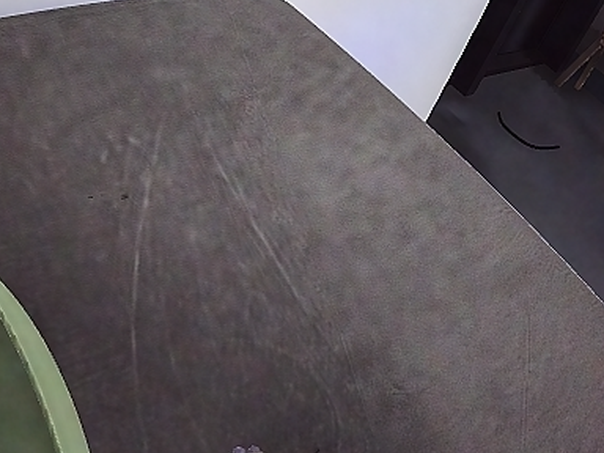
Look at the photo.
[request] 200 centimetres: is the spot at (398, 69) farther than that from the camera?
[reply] Nope
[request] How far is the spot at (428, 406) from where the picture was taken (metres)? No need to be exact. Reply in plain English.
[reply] In camera coordinates, the spot at (428, 406) has a depth of 0.42 metres.
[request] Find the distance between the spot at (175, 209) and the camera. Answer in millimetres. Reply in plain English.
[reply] The camera is separated from the spot at (175, 209) by 470 millimetres.
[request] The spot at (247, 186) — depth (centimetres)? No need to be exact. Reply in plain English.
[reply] The estimated depth of the spot at (247, 186) from the camera is 51 centimetres.
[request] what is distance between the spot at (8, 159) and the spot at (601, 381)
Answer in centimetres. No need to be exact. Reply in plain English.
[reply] The distance separating the spot at (8, 159) and the spot at (601, 381) is roughly 52 centimetres.
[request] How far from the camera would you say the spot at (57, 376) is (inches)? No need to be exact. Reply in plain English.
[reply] The distance from the camera to the spot at (57, 376) is 7 inches.
